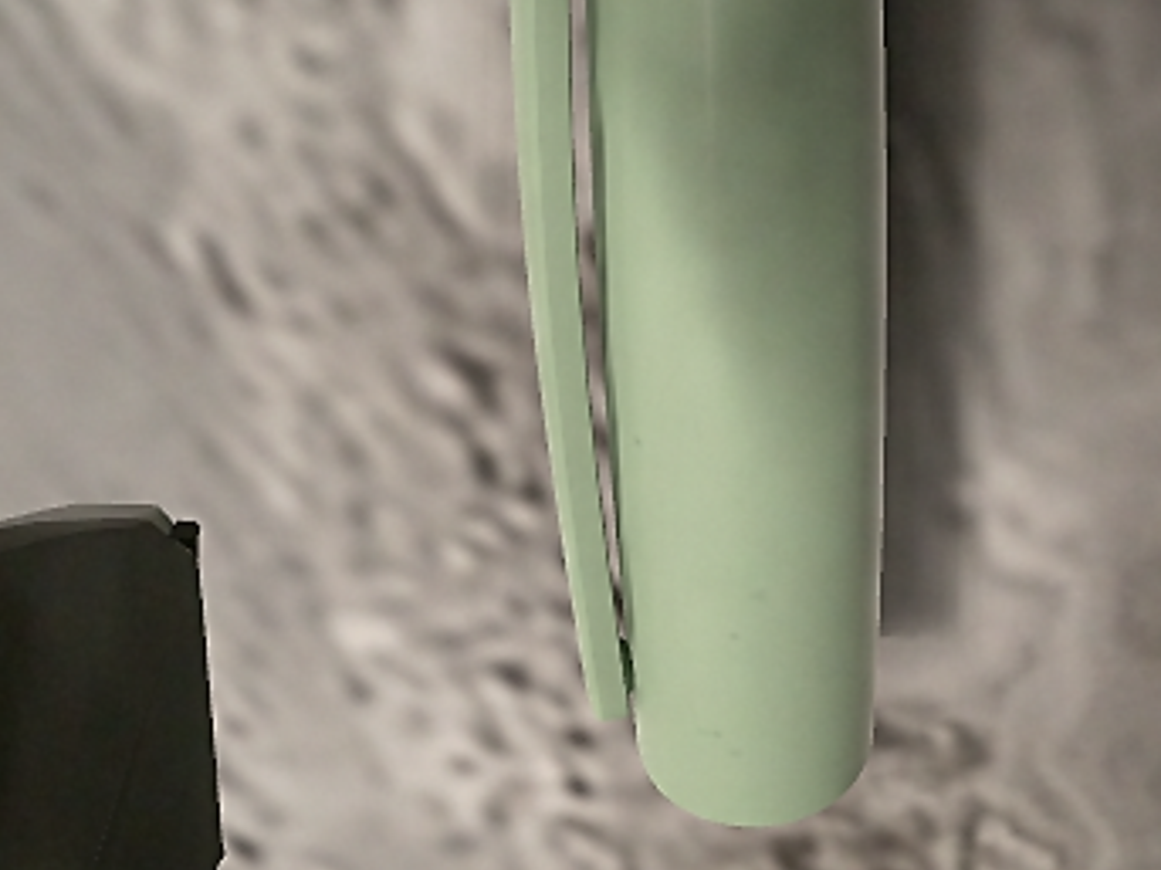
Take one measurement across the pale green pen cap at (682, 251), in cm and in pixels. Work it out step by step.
Physical size ≈ 1.6 cm
Endpoints: (524, 255), (886, 248)
Size in the image = √((886 − 524)² + (255 − 248)²) = 362 px
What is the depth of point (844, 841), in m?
0.152
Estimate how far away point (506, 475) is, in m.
0.131
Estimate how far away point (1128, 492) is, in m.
0.133
